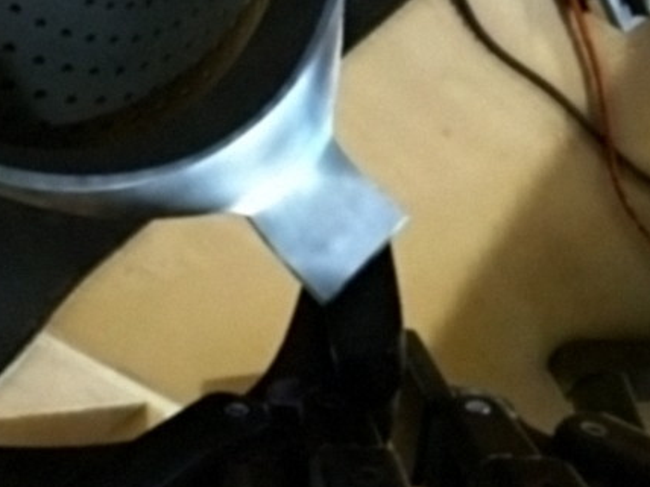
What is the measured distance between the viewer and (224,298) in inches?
16.73

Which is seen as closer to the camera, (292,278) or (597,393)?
(292,278)

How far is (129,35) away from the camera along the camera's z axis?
106 mm

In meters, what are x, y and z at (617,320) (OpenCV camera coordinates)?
(0.202, 0.056, 0.512)

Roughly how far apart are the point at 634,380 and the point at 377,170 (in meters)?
0.261

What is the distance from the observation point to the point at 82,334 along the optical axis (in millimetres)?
420

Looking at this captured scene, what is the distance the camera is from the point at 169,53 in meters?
0.115

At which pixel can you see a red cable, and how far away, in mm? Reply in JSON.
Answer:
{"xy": [600, 82], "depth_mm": 376}

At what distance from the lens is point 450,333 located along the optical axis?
19.15 inches

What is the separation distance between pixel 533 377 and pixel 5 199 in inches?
15.61

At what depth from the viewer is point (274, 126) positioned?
0.116 meters

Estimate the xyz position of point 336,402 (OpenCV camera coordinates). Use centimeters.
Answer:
(0.2, 2.9, 12.2)

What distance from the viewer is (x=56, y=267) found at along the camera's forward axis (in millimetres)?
375

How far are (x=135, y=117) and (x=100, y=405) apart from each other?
0.362 metres

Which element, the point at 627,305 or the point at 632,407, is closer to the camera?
the point at 632,407

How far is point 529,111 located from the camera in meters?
0.388

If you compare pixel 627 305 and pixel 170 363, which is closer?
pixel 170 363

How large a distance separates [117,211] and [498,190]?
336 mm
